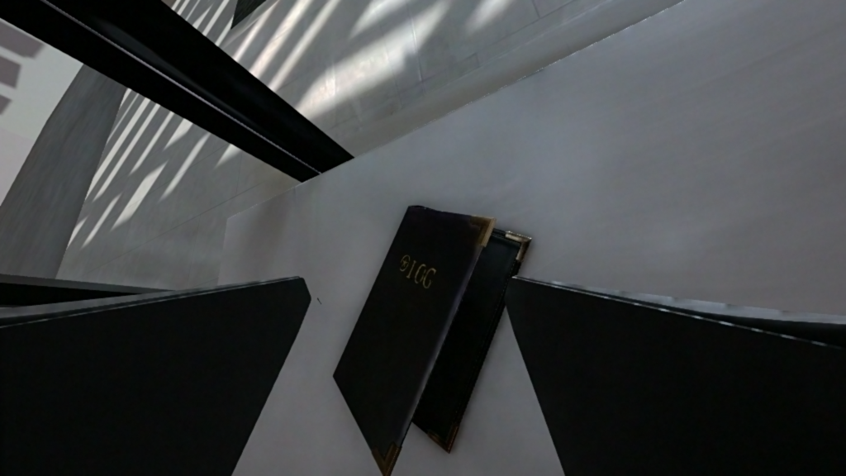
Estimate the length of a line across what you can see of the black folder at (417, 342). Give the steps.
True size ≈ 22.1 cm
Endpoints: (374, 458), (467, 214)
Size in the image = √((467 − 374)² + (458 − 214)²) = 261 px
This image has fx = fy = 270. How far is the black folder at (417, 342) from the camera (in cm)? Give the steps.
Depth = focal length × true size ÷ size in the image = 270 × 22.1 ÷ 261 = 22.9 cm
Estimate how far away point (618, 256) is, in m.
0.248
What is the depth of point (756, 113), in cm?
23.2
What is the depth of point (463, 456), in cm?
25.8
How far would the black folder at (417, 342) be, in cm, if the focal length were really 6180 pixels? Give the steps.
Depth = focal length × true size ÷ size in the image = 6180 × 22.1 ÷ 261 = 523.3 cm
